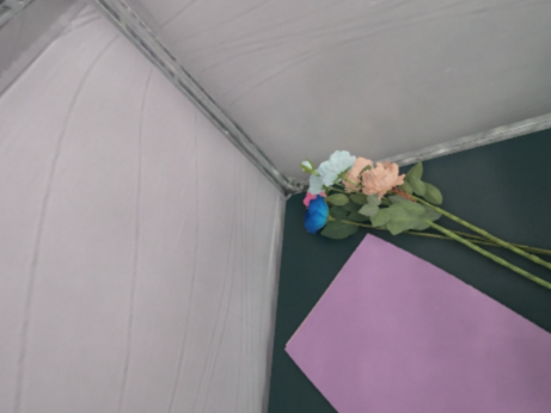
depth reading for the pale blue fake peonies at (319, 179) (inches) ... 23.9
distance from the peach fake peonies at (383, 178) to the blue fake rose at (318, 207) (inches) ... 5.4
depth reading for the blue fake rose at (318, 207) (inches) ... 22.7
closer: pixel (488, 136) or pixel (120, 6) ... pixel (120, 6)
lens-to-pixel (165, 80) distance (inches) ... 18.4
